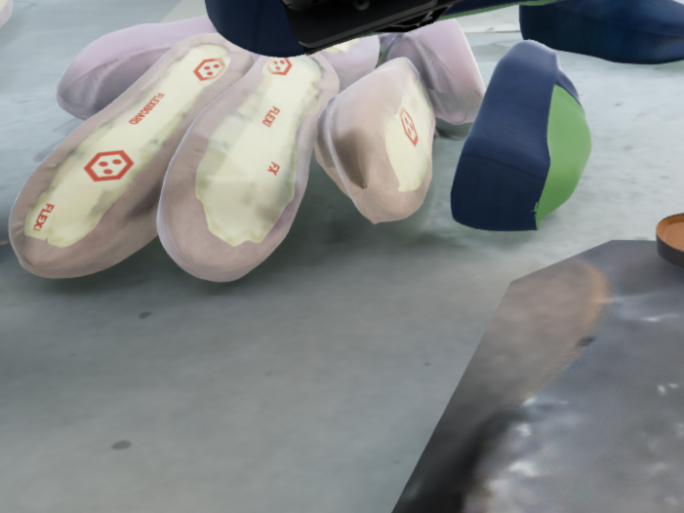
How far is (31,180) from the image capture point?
0.801 meters

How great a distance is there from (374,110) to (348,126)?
0.084ft

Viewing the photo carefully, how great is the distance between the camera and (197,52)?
2.968 feet

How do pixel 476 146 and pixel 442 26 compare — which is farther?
pixel 442 26

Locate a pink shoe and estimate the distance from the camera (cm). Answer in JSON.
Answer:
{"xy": [232, 219], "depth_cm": 76.1}

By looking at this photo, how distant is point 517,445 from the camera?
0.449m

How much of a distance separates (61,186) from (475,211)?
27.0cm

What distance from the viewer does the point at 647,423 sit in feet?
1.489

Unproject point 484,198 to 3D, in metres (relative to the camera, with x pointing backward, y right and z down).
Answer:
(-0.775, 0.092, -0.038)

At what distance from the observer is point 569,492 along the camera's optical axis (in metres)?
0.420

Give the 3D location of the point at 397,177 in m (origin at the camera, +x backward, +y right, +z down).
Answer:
(-0.794, 0.037, -0.052)

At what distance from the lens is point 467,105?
96.6cm

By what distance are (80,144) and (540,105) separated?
12.46 inches

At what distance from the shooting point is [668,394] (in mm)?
471

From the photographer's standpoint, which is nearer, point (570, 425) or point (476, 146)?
point (570, 425)

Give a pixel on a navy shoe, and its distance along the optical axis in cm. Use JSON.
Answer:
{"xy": [504, 150], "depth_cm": 77.8}

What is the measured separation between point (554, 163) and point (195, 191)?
0.236m

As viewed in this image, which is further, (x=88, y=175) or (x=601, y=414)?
(x=88, y=175)

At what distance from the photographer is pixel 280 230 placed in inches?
30.55
